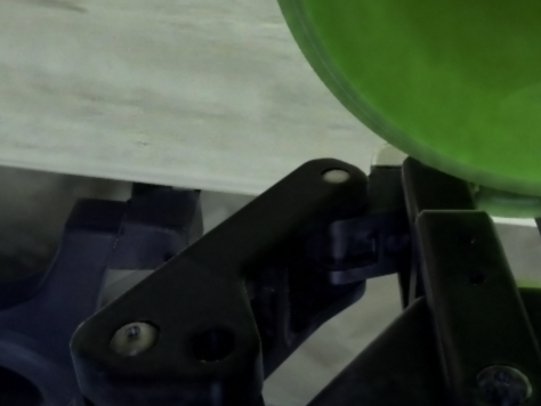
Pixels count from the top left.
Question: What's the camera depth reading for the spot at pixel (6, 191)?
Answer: about 1372 millimeters

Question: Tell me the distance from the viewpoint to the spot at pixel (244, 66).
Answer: about 203 millimeters

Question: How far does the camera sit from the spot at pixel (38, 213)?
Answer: about 1413 millimeters

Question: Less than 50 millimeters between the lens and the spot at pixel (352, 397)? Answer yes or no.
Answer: no

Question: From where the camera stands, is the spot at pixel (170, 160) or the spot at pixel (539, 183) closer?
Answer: the spot at pixel (539, 183)

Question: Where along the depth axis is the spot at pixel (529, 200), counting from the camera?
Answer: about 115 millimeters

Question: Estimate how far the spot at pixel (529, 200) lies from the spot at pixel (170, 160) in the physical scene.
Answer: about 147 millimeters

